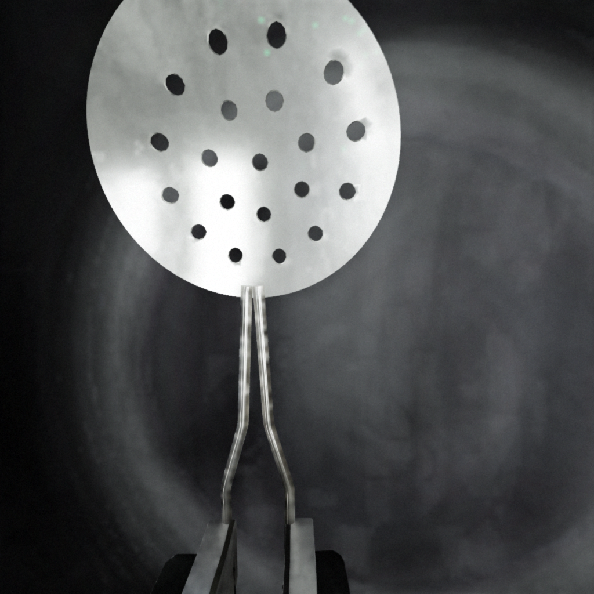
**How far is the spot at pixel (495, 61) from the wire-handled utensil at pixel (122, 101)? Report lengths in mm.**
99 millimeters.

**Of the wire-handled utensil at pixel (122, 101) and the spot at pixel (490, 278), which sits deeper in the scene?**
The spot at pixel (490, 278).

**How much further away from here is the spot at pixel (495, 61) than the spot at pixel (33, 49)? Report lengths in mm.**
21 millimeters.

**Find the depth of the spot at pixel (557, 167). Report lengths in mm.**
92 millimeters.

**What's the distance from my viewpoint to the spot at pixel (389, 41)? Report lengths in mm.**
87 millimeters.

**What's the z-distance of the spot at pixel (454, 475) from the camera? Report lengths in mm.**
110 millimeters.

